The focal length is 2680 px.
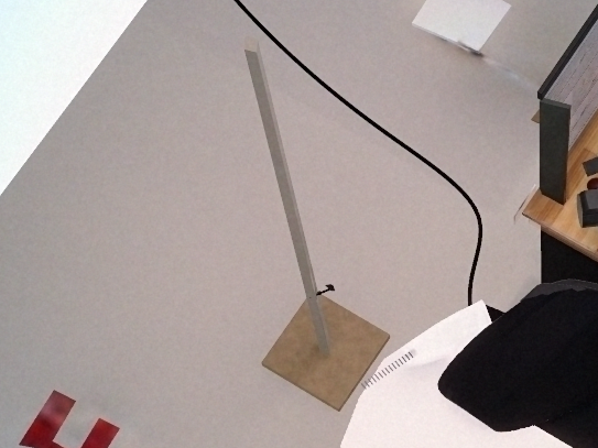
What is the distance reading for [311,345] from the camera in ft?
16.89

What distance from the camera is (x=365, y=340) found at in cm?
514.2

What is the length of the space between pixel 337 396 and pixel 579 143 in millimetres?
752

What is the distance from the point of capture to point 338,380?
5115 millimetres

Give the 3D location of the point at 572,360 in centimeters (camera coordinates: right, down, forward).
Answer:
(45.7, 22.9, 447.5)

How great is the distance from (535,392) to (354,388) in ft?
2.24

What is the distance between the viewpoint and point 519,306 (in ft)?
14.83

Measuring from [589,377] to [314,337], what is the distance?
79.2cm

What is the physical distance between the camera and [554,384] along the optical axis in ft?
14.74

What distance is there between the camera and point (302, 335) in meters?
5.16

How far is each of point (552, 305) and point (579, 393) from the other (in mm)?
171

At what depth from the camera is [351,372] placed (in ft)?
16.79

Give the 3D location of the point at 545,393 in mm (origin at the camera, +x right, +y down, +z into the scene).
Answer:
(415, 286, 4501)

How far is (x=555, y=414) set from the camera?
14.900 ft

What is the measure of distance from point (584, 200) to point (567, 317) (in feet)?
0.70

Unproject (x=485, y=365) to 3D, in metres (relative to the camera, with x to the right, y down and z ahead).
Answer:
(0.314, 0.239, 4.505)

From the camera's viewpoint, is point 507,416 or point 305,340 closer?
point 507,416

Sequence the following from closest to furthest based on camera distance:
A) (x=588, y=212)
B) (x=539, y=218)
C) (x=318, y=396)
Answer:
(x=588, y=212)
(x=539, y=218)
(x=318, y=396)

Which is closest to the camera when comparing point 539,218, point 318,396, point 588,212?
point 588,212

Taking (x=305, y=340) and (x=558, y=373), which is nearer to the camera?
(x=558, y=373)

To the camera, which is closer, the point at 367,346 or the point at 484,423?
the point at 484,423

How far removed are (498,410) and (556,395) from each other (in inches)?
4.02

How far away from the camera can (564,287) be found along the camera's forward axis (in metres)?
4.48
